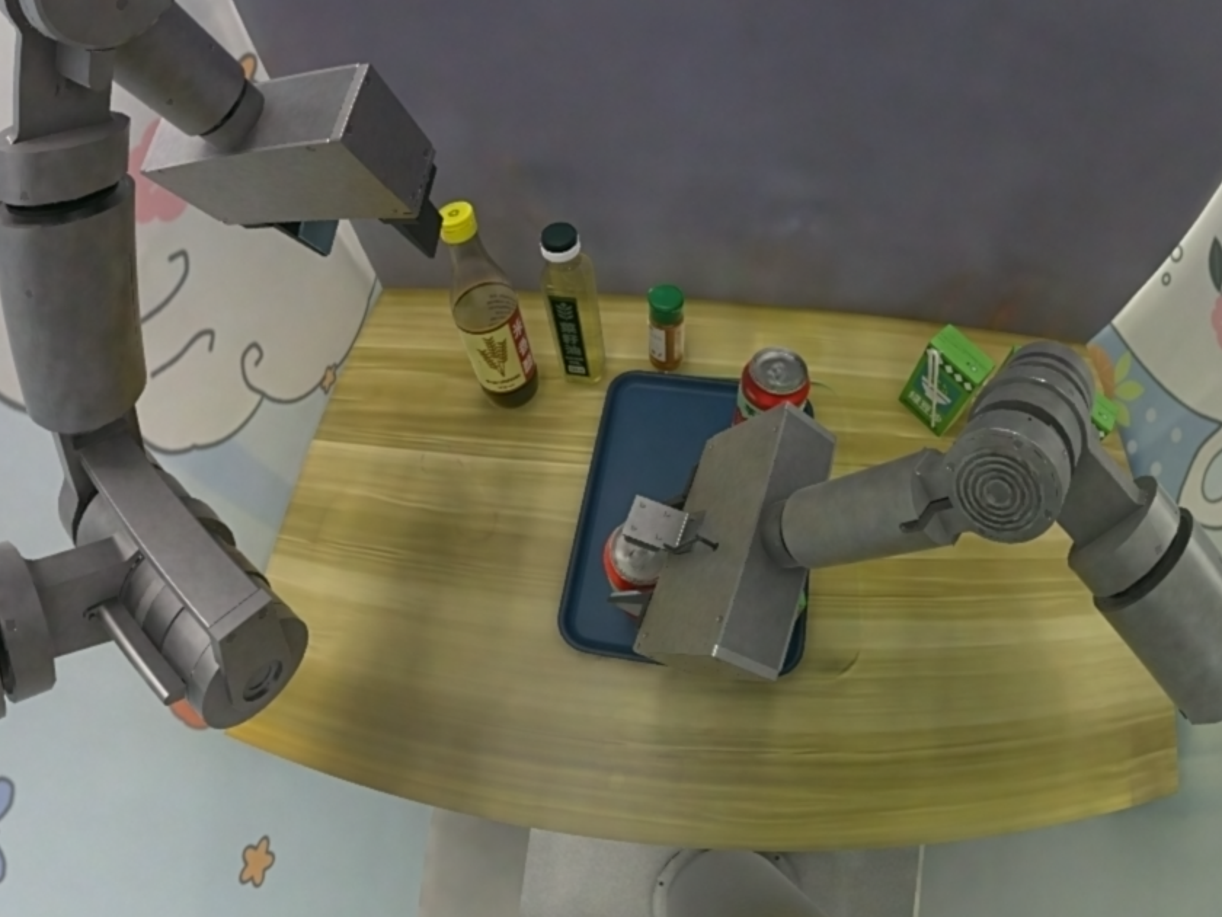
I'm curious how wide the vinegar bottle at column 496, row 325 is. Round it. 6 centimetres
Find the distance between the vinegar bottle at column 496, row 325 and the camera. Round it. 52 centimetres
